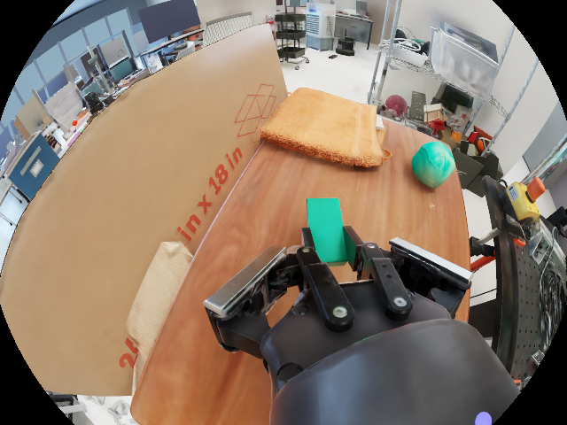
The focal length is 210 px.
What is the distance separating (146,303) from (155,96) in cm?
20.8

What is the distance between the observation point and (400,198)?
247 millimetres

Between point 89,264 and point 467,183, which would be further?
point 467,183

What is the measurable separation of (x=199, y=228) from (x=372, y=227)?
8.42 inches

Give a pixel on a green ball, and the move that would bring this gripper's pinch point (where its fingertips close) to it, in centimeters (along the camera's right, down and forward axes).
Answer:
(432, 155), offset (16.1, -9.6, 4.4)

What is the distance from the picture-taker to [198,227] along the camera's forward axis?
24.7 centimetres

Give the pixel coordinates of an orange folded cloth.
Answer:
[357, 139]

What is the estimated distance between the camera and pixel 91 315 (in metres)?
0.111

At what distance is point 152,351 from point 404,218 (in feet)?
1.112

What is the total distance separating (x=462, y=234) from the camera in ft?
0.701

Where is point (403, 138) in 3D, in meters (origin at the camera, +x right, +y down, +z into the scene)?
(0.219, -0.135, 0.314)

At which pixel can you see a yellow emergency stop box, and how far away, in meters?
[510, 197], 0.228 meters

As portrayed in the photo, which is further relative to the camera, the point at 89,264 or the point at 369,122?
the point at 369,122

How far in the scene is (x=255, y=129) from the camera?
32.5cm

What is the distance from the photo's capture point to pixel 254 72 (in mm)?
279

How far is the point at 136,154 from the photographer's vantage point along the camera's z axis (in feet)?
0.485

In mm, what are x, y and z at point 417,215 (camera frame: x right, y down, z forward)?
(178, 4, 232)

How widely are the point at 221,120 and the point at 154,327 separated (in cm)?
26.4

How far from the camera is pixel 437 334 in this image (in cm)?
3.0

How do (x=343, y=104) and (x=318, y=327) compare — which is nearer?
(x=318, y=327)
